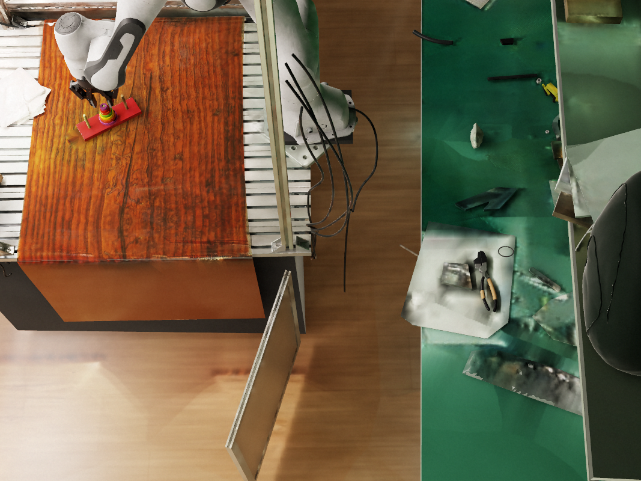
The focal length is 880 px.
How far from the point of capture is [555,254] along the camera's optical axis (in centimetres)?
232.9

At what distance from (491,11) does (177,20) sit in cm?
96.2

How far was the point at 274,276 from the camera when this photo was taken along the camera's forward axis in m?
2.531

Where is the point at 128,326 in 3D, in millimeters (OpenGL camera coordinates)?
(-634, -283, -2909)

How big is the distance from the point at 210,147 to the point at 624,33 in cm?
115.1

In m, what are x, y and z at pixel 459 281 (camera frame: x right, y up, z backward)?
(0.364, -0.107, -2.284)

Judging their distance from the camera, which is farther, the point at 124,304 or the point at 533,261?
the point at 124,304

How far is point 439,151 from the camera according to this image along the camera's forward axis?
2476 millimetres

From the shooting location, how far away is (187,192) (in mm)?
2422

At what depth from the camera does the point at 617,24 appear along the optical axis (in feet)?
7.396

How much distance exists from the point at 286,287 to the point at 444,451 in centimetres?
61.5

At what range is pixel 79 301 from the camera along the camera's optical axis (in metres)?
2.598

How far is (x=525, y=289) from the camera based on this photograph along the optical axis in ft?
7.501

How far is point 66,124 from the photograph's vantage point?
2528 mm

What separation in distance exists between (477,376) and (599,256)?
526 millimetres

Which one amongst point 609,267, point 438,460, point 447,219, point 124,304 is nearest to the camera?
point 609,267

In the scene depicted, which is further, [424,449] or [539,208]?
[539,208]
